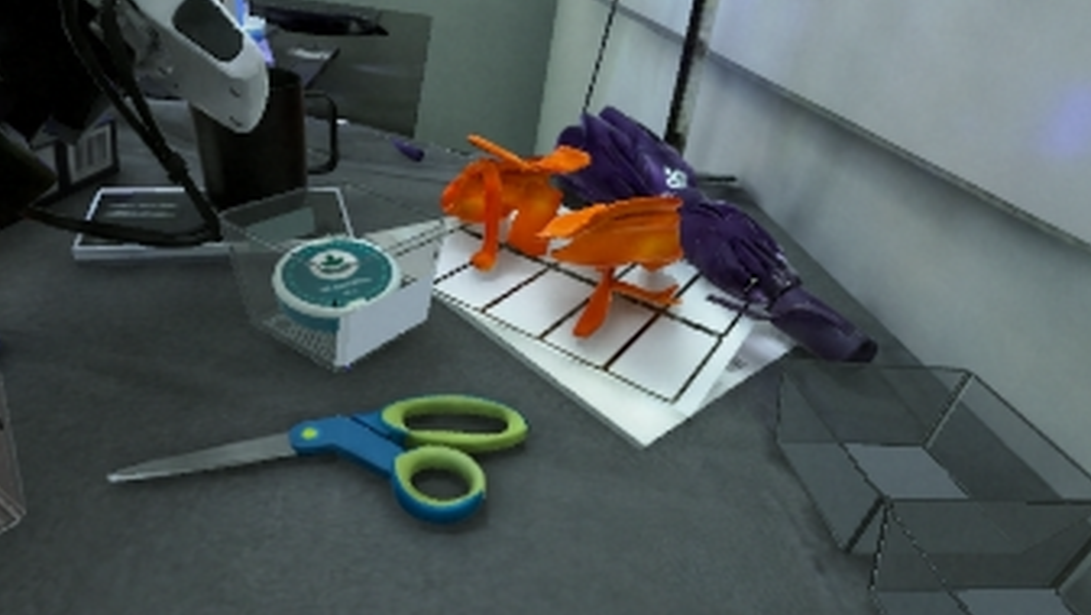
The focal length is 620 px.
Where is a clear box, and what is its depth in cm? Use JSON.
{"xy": [390, 302], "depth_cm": 37.6}
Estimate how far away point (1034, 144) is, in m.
0.399
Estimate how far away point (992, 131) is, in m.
0.430
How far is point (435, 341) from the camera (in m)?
0.419
